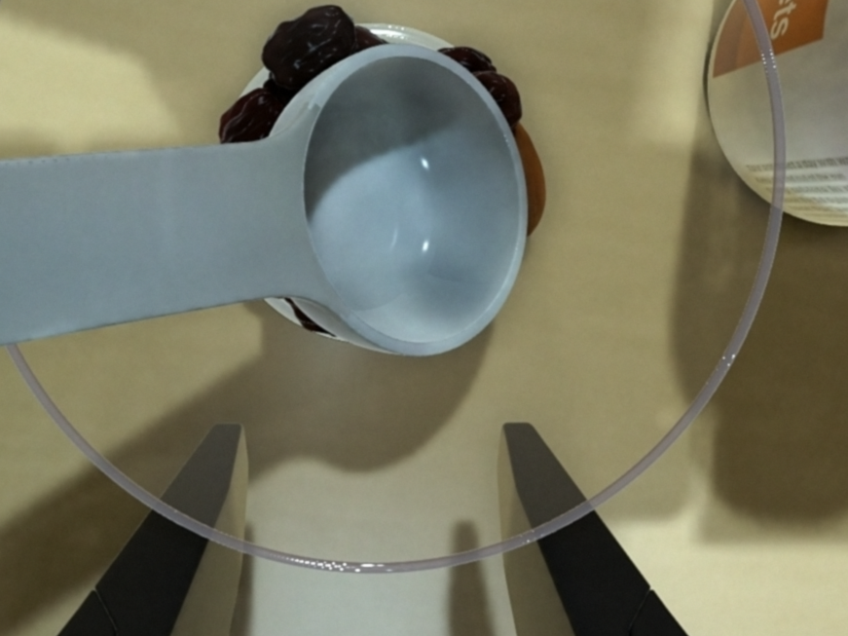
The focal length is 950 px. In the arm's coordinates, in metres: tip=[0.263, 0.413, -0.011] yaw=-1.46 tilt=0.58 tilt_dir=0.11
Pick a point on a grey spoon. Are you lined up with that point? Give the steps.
Grey spoon: at (373, 195)
Where the gripper would land: (372, 397)
Gap right in the image ≈ 0.001 m
Gap up in the image ≈ 0.036 m
Image right, in the arm's axes = (cos(yaw), sin(yaw)) = (cos(-1.46), sin(-1.46)) = (0.111, -0.994)
Image up, in the arm's axes = (-sin(yaw), cos(yaw)) = (0.994, 0.111)
Move = gap right × image right + gap up × image up = 0.001 × (0.111, -0.994) + 0.036 × (0.994, 0.111) = (0.036, 0.003) m
Goal = tip + move = (0.263, 0.413) + (0.036, 0.003) = (0.299, 0.416) m
Length of the move = √(0.036² + 0.003²) = 0.036 m
Lined up (within 0.02 m)? 0.036 ≥ 0.02, so no
